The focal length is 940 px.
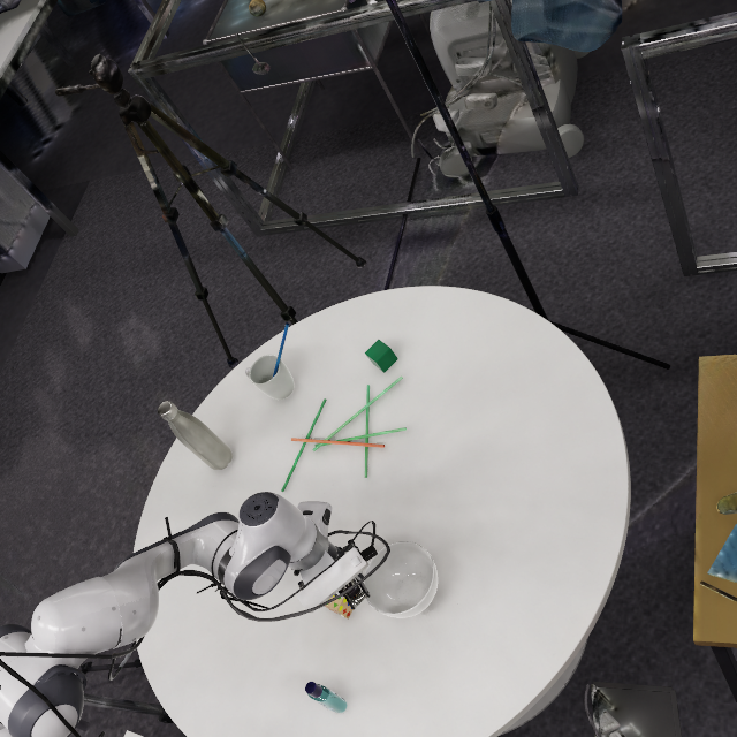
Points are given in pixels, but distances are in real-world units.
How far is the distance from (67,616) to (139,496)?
2111 millimetres

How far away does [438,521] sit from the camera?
6.501ft

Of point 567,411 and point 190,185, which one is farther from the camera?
point 190,185

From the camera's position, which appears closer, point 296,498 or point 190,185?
point 296,498

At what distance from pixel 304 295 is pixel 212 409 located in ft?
4.168

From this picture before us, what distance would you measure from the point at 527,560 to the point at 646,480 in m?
0.914

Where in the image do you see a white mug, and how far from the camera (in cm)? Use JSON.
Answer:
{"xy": [265, 374], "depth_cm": 237.2}

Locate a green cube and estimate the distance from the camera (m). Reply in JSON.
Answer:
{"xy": [379, 348], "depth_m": 2.253}

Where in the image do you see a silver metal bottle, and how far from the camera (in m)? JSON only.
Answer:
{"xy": [210, 442], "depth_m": 2.244}

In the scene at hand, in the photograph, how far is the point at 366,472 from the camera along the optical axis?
6.959 ft

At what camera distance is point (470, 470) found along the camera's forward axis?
201.6cm

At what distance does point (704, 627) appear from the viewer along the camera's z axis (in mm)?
1637

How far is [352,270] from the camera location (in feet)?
11.854

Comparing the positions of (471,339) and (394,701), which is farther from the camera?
(471,339)

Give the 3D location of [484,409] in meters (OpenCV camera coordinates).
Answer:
(0.257, 0.091, 2.088)

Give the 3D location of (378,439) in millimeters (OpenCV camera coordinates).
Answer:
(23, 163, 2168)

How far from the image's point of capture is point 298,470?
87.28 inches

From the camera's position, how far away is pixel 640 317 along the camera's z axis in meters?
2.938

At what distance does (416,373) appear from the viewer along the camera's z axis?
7.307ft

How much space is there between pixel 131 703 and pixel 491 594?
0.938m
